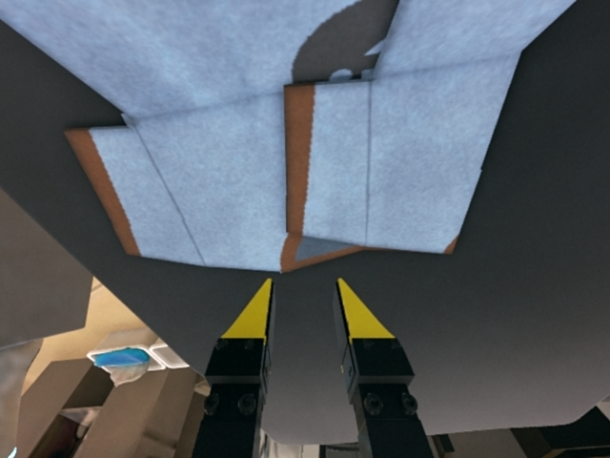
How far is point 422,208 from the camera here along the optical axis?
0.180m

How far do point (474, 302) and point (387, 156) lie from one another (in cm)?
22.2

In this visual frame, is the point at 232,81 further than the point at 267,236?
No

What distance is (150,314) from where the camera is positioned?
25.7 cm

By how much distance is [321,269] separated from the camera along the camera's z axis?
22.7 centimetres

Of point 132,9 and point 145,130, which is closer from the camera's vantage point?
point 132,9

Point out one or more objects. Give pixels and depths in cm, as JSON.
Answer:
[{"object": "white tub", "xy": [133, 353], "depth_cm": 137.7}]

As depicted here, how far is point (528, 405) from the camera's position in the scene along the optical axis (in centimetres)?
45.6

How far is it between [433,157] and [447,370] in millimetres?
366

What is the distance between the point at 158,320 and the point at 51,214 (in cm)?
15.4

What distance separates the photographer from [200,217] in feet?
0.592

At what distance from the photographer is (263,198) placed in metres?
0.174

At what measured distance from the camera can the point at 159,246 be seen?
195mm

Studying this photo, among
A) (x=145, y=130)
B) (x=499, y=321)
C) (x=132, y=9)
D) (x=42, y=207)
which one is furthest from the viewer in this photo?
(x=499, y=321)

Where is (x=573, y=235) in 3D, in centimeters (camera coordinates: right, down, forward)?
(24.2, 0.5, 21.5)

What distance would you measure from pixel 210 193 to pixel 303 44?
0.371ft

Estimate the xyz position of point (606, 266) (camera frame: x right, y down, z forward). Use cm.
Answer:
(30.3, 3.8, 24.1)

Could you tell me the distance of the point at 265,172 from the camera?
6.36 inches
